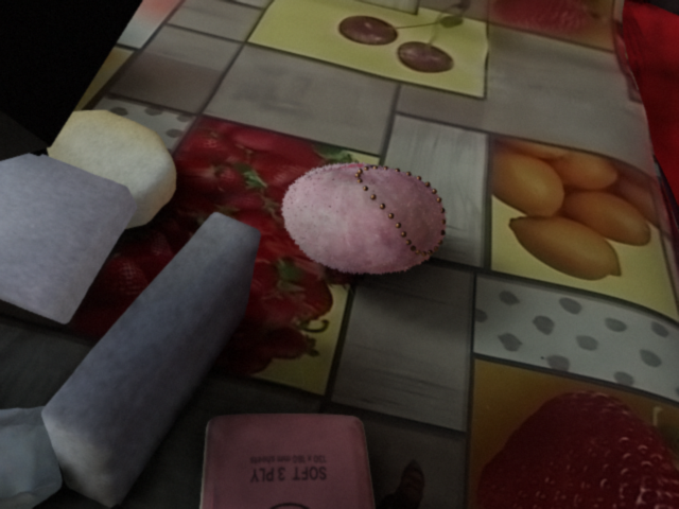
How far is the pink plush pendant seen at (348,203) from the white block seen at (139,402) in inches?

4.3 in

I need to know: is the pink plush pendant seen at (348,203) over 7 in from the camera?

Yes

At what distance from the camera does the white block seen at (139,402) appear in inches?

6.9 in

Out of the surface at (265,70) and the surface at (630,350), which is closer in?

The surface at (630,350)

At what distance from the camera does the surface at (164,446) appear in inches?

8.5 in

